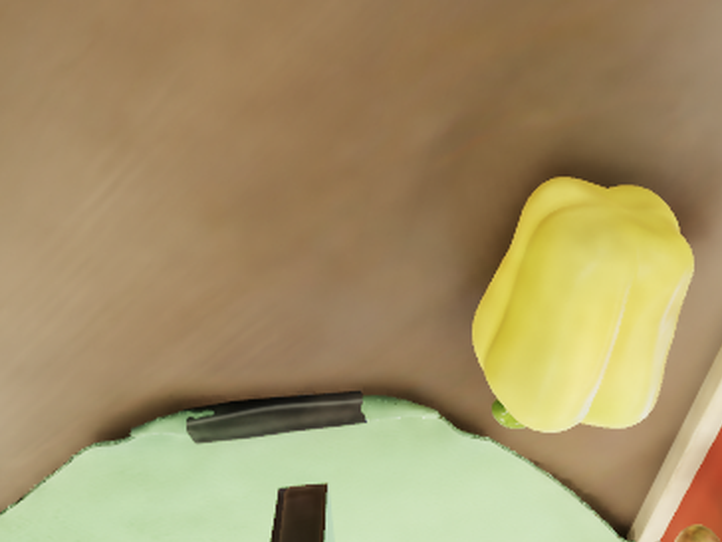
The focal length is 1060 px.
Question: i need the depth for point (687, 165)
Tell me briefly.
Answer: About 257 millimeters.

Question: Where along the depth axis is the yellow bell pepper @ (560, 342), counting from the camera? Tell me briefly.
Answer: Close to 243 millimeters.

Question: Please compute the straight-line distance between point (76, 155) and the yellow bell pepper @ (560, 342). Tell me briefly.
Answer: I'd say 120 millimeters.

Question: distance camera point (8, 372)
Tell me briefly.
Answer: Its depth is about 300 millimeters.

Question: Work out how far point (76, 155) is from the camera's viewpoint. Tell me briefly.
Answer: Its depth is about 248 millimeters.

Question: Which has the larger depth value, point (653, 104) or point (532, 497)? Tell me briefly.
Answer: Point (532, 497) is further.

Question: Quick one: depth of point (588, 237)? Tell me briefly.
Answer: It's 233 millimeters away.

